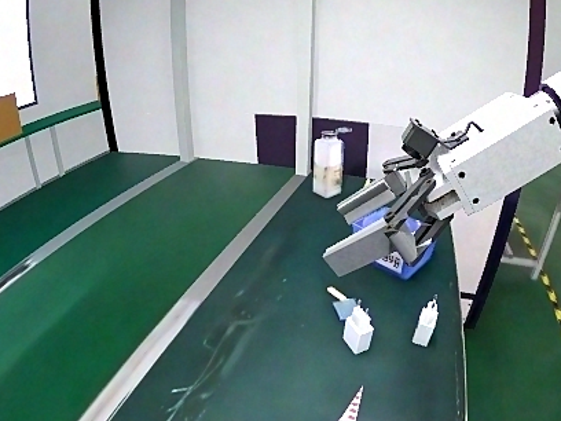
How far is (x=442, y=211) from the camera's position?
0.734 feet

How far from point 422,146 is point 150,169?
107.7 cm

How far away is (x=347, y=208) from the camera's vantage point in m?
0.333

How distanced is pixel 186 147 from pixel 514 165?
1126mm

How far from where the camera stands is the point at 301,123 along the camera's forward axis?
993 mm

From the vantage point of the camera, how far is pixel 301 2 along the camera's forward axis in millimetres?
830

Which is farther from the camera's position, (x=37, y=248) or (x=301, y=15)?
(x=301, y=15)

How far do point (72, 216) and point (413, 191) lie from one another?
0.920 metres

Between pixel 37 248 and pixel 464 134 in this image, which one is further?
pixel 37 248

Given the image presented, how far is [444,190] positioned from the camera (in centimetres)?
21.7

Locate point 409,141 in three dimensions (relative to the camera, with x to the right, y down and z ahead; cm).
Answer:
(9.6, -5.4, 24.0)

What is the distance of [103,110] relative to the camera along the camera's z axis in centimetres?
143.1

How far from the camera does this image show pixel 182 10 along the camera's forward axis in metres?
0.970

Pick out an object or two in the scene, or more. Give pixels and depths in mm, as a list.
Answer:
- white charger [424,321]: 437 mm
- white bottle [332,172]: 882 mm

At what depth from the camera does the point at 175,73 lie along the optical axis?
106.5cm

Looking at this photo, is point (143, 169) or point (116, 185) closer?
point (116, 185)

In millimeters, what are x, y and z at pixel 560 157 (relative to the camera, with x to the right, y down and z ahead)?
(194, -42, 178)

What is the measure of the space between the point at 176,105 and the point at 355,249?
1.048 metres
